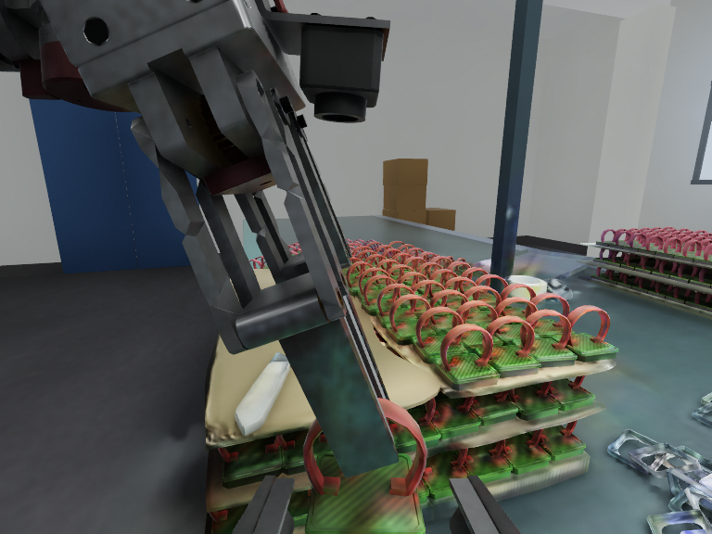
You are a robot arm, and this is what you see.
Does the white flat bar lie left or right of the jaws? Answer: left
What left-right shift would put the TCP in line with the green square block @ column 450, row 368 in centimeters? Positive means left. Answer: -7.6
How big is the sideways gap from the hand to the surface at column 250, row 372, and which way in centimeters? Positive means left. Answer: +10.4
How much more forward travel do the fingers need to be level with the green square block @ column 450, row 368 in centimeters? Answer: 16.2
In the end effector frame, what up/down move lines me up with the green square block @ column 450, row 368 in centimeters? Use signs: + is down. Answer: -1.1
